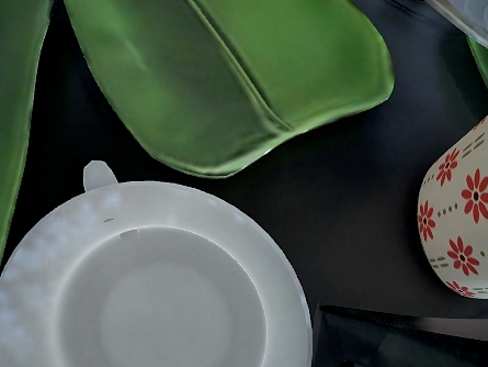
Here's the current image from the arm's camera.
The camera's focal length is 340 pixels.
(1) How far to go forward till I'm level with the green leaf platter at (160,45)?
Solution: For the fingertips to be even with the green leaf platter at (160,45), the arm must advance 3.6 in.
(2) With a tolerance of 2 in, is the gripper pointed at the white cup at (120,304)?
Solution: yes
(3) What's the left-right separation from the fingertips to the spot at (70,335)?
Solution: Seen from the wrist camera, the spot at (70,335) is offset from the fingertips by 1.2 in left.
(4) gripper pushed 3 in where it points... still short of the white cup at (120,304)?
Solution: no
(5) By how much should the gripper move forward to bring its tips level with the spot at (179,262)?
Solution: Along where the gripper points, the separation between its tips and the spot at (179,262) is 1.8 in.
(6) How far left/right must the TCP travel to sit in line with the spot at (179,262)?
Solution: Measured sideways from the fingers, the position of the spot at (179,262) is 0.3 in right.
(7) Ignoring left-right and up-down, how far ahead of the fingers along the tool axis is the spot at (70,335)?
Solution: In the gripper's forward direction, the gap from the tips to the spot at (70,335) measures 1.0 in.
